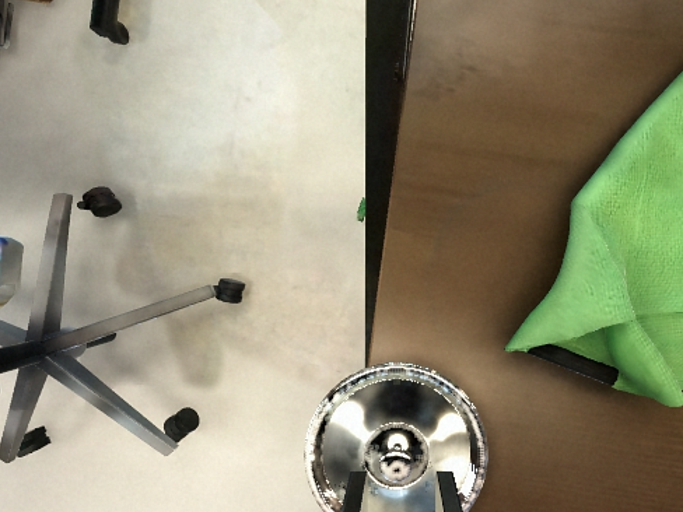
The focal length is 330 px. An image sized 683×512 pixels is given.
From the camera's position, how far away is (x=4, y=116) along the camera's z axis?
1.060 meters

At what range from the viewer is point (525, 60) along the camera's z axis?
0.550ft

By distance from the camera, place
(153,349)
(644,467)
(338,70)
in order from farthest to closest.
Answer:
(153,349)
(338,70)
(644,467)

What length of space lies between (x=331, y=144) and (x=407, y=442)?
83.5cm

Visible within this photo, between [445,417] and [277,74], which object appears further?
[277,74]

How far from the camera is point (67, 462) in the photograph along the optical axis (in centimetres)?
101.6

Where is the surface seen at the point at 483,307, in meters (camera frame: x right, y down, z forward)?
(0.081, 0.028, 0.167)

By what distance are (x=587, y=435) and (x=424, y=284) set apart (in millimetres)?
122

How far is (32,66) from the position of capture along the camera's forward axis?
1.049 metres

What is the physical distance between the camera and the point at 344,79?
90.1 centimetres

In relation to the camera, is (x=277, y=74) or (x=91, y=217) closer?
(x=277, y=74)

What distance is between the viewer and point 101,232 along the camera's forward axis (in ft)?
3.313

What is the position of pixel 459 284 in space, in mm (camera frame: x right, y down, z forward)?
(68, 16, 170)

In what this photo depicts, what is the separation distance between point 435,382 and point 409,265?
0.065m

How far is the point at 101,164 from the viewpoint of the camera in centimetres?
101.3

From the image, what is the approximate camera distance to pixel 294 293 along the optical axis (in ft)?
3.001

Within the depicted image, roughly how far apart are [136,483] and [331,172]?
978 millimetres

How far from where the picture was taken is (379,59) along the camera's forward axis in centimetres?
24.0

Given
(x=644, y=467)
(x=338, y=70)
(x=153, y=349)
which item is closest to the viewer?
(x=644, y=467)

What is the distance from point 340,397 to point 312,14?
1.025m

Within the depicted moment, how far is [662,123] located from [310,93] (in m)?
0.881

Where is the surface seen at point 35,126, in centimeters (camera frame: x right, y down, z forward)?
(-75.5, -33.0, 104.5)
